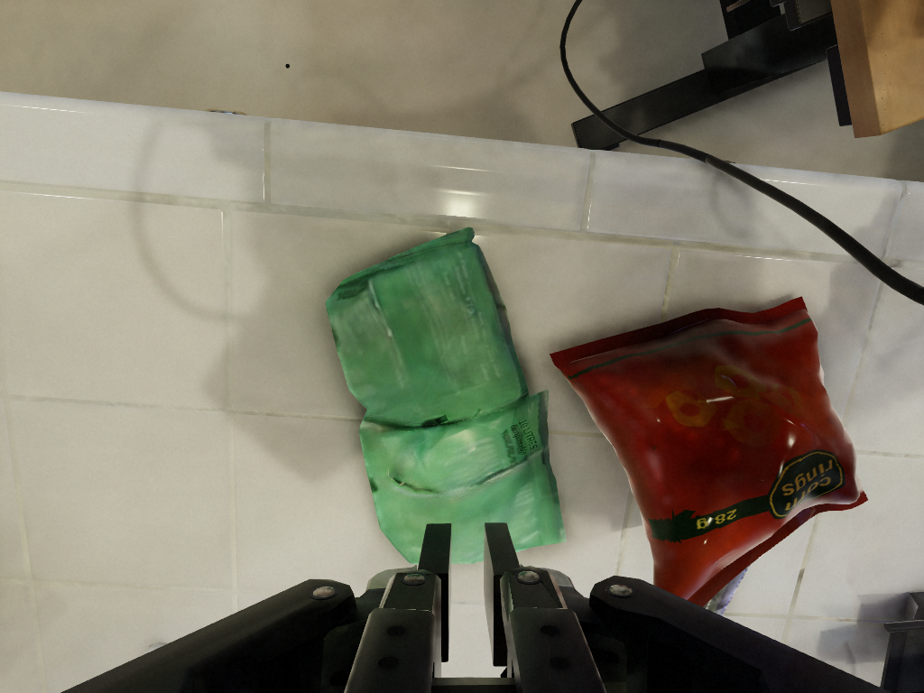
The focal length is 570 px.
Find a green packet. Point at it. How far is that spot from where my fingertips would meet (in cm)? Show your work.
Where the fingertips would meet: at (470, 556), depth ≈ 16.9 cm
Green packet: at (447, 424), depth ≈ 29.6 cm
Ahead = object depth - fingertip depth = 29.6 - 16.9 = 12.7 cm
Right of the fingertips ≈ -1.0 cm
Down from the fingertips ≈ -2.1 cm
Straight-line distance = √(ahead² + right² + down²) = √(12.7² + (-1.0)² + (-2.1)²) = 12.9 cm
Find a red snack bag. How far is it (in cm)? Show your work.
Location: (710, 422)
Opposite edges: (673, 319), (775, 545)
Size in the image = √((775 - 673)² + (545 - 319)²) = 248 px
True size ≈ 11.5 cm
Distance = focal length × true size / size in the image = 570 × 11.5 / 248 = 26.4 cm
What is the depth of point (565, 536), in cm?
31.8
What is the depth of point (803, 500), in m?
0.249
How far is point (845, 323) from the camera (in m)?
0.302
